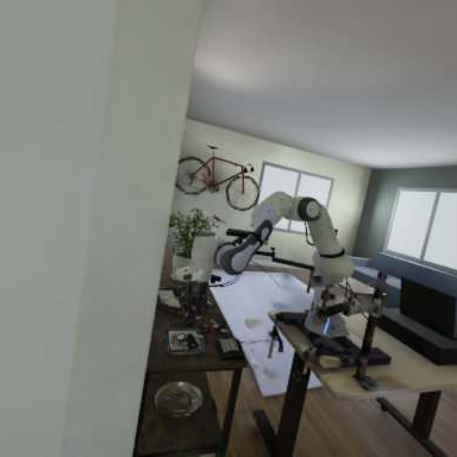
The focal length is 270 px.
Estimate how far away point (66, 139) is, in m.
0.443
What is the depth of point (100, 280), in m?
0.488
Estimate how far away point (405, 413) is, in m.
2.042
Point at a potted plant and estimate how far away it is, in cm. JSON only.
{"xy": [185, 260], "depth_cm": 167.6}
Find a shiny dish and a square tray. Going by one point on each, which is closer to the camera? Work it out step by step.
Shiny dish: pixel (175, 396), depth ~ 121.7 cm
Square tray: pixel (168, 336), depth ~ 103.6 cm
Comparison: 103.6 < 121.7
Answer: square tray
